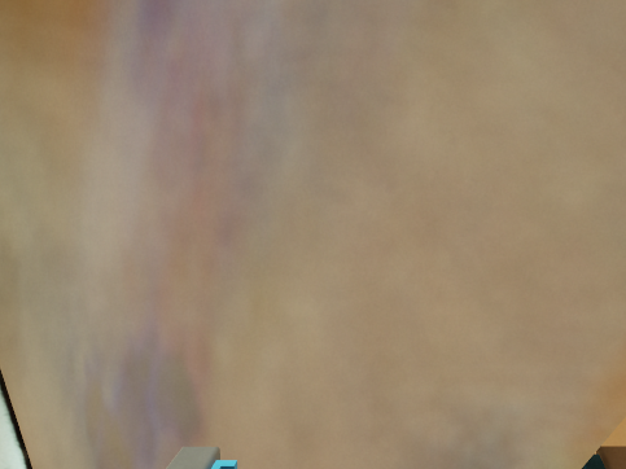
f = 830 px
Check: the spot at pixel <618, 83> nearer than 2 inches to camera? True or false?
false
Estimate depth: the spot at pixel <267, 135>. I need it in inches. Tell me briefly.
6.4 inches.
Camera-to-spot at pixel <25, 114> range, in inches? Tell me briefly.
Around 12.0 inches.
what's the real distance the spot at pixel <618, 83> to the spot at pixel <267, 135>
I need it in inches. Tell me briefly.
Roughly 3.3 inches.
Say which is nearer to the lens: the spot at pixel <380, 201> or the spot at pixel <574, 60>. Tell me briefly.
The spot at pixel <574, 60>.
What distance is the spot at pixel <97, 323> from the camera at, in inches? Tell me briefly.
10.0 inches from the camera.
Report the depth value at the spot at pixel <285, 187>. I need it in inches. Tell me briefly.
About 6.2 inches from the camera.
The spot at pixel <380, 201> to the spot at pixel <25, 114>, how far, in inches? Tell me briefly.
About 8.1 inches apart.
